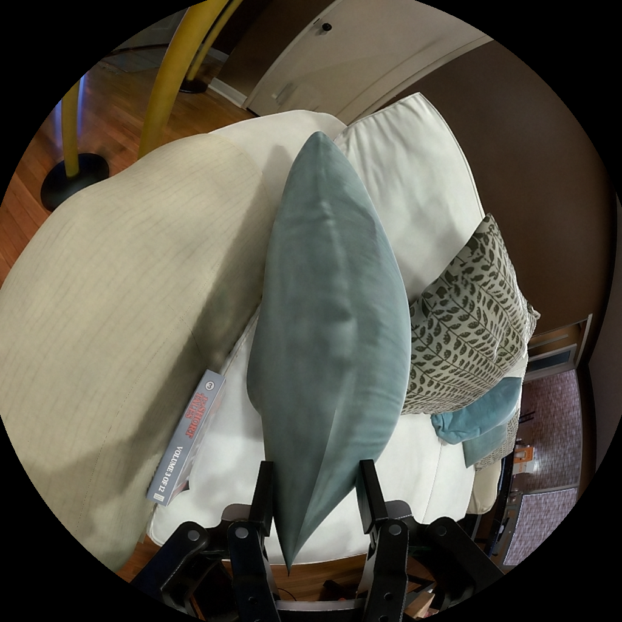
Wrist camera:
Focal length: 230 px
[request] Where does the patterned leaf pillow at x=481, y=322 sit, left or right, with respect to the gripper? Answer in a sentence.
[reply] In this image, the patterned leaf pillow at x=481, y=322 sits on the gripper's right.
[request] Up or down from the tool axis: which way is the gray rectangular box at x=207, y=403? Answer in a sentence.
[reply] For pointing at the gray rectangular box at x=207, y=403, the required vertical shift in the gripper's own frame is down.
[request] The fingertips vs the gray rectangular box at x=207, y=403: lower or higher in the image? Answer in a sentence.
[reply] The fingertips are lower in the image.
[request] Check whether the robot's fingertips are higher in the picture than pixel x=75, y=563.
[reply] Yes.
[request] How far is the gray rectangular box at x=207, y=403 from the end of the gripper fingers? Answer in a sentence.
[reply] Measured from the fingertips, the gray rectangular box at x=207, y=403 is 164 mm away.
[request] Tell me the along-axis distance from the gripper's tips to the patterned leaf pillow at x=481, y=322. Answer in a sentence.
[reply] The remaining forward travel before the fingers are even with the patterned leaf pillow at x=481, y=322 is 197 mm.
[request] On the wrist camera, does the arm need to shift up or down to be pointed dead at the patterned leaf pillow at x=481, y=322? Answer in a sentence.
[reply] For the fingers to point right at the patterned leaf pillow at x=481, y=322, the wrist-cam view says move up.
